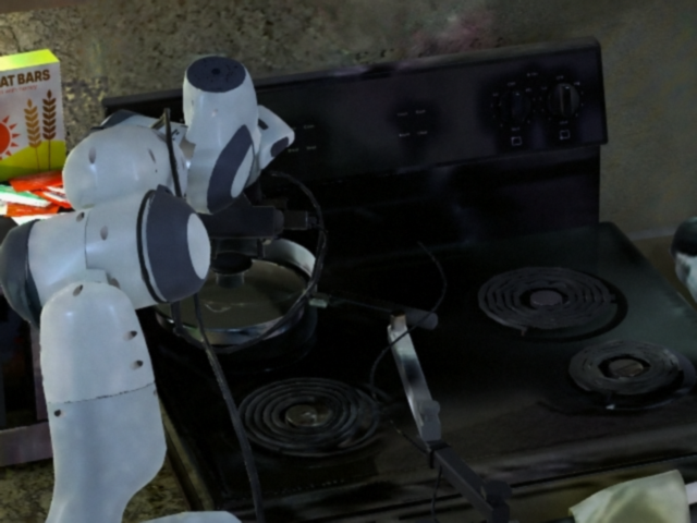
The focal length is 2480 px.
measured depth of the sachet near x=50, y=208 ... 3.18 m
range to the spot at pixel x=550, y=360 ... 3.28 m
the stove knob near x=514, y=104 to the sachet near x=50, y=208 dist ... 0.70 m
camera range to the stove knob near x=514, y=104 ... 3.47 m
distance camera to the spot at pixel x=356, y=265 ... 3.53 m
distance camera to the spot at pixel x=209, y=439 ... 3.11 m
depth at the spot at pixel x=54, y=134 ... 3.26 m
